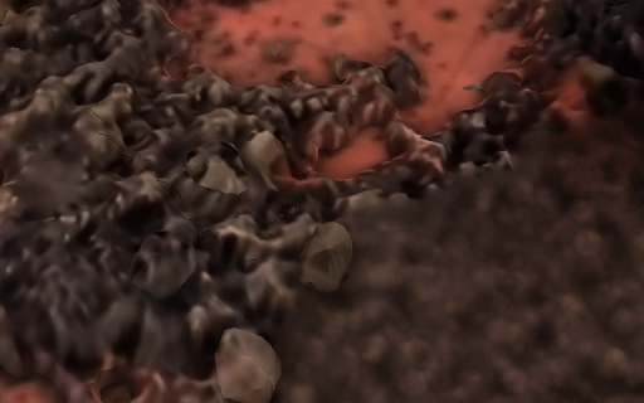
is point <195, 243> closer than 44 cm to the camera
Reply YES or NO. NO
For this image, determine the depth of the soil clod at <239, 349>. (Unit: cm) Digits only. 61.8
Work out how far the soil clod at <239, 349> is from point <468, 189>. (Unit: cm) Digits only. 8.5
what is distance of point <372, 336> to the camera
(Unit: cm) Digits only. 63.4
Give the depth of point <48, 179> relative to the camera. (Unit: cm) Digits only. 65.0
Estimate how far point <360, 241> lies from point <618, 194> in the physical scene. (Unit: cm) Digits only. 7.4
How long would a straight line from point <195, 243> to point <48, 179> be? (Unit: cm) Digits only. 4.5
